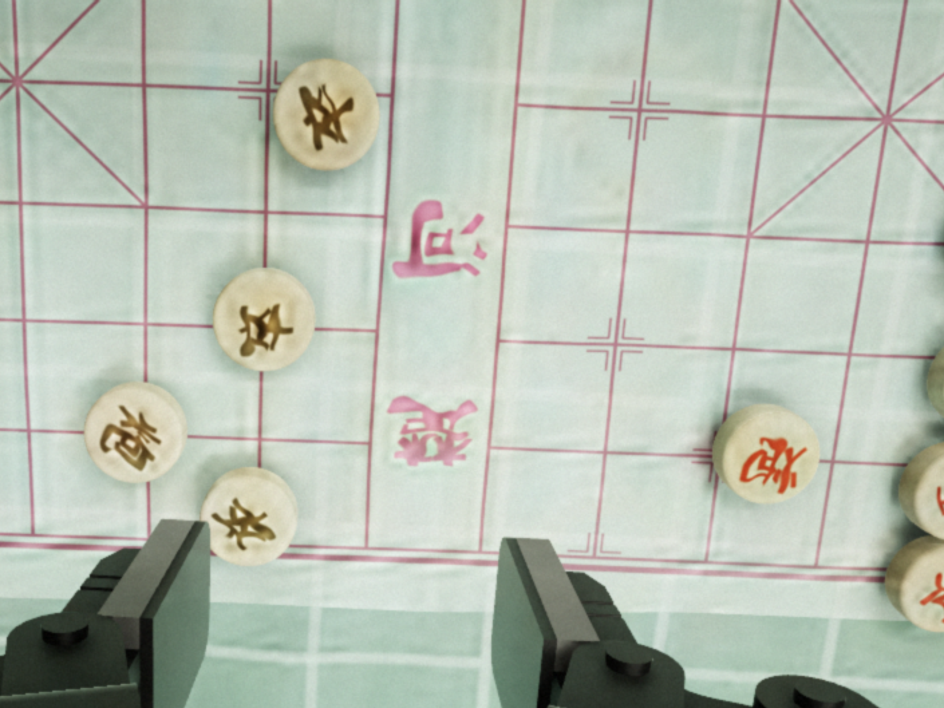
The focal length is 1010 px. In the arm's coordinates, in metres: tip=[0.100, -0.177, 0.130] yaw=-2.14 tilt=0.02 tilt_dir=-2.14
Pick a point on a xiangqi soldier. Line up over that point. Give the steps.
Xiangqi soldier: pixel (244, 323)
Going straight down, the gripper lands at: (357, 414)
Error right in the image ≈ -0.029 m
Error up in the image ≈ 0.024 m
Image right, in the arm's axes = (cos(yaw), sin(yaw)) = (cos(-2.14), sin(-2.14)) = (-0.539, -0.842)
Image up, in the arm's axes = (-sin(yaw), cos(yaw)) = (0.842, -0.539)
Move = error right * image right + error up * image up = -0.029 * (-0.539, -0.842) + 0.024 * (0.842, -0.539) = (0.036, 0.011) m
Goal = tip + move = (0.100, -0.177) + (0.036, 0.011) = (0.136, -0.166) m
Length of the move = sqrt(0.036^2 + 0.011^2) = 0.038 m
Lined up before moving (within 0.02 m)? 0.038 >= 0.02, so no
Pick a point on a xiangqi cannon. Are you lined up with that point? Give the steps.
Xiangqi cannon: pixel (778, 458)
Going straight down, the gripper lands at: (357, 414)
Error right in the image ≈ 0.107 m
Error up in the image ≈ -0.004 m
Image right, in the arm's axes = (cos(yaw), sin(yaw)) = (cos(-2.14), sin(-2.14)) = (-0.539, -0.842)
Image up, in the arm's axes = (-sin(yaw), cos(yaw)) = (0.842, -0.539)
Move = error right * image right + error up * image up = 0.107 * (-0.539, -0.842) + (-0.004) * (0.842, -0.539) = (-0.061, -0.088) m
Goal = tip + move = (0.100, -0.177) + (-0.061, -0.088) = (0.039, -0.265) m
Length of the move = sqrt((-0.061)^2 + (-0.088)^2) = 0.107 m
Lined up (within 0.02 m)? 0.107 >= 0.02, so no
